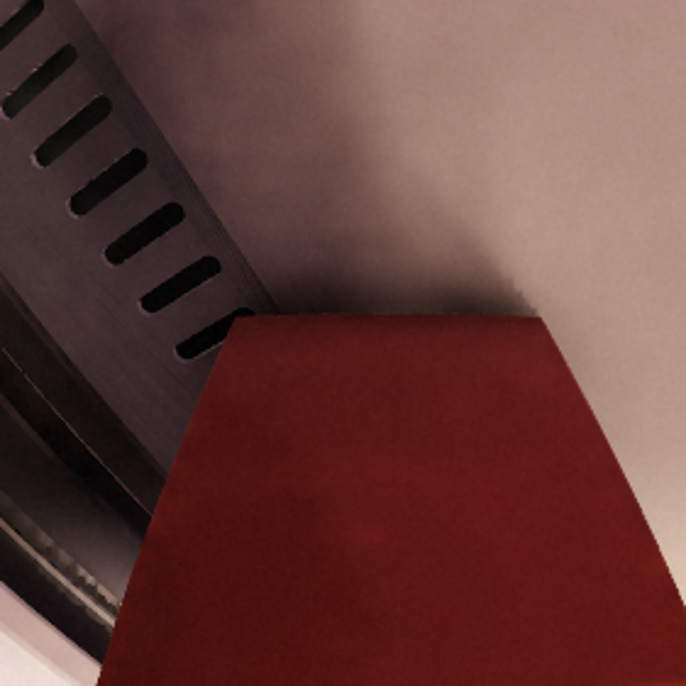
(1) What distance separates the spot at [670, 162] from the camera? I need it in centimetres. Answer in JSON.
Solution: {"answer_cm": 8.8}
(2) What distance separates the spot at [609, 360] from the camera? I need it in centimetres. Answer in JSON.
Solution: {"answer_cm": 10.5}
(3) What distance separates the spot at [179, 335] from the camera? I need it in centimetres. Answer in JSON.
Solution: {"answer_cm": 10.8}
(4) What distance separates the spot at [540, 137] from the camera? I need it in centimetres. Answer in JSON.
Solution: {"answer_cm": 8.8}
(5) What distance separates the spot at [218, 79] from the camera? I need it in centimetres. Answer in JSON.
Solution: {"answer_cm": 8.7}
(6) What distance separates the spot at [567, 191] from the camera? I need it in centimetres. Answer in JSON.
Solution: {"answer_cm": 9.2}
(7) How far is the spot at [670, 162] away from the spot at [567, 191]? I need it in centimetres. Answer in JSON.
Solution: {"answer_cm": 1.8}
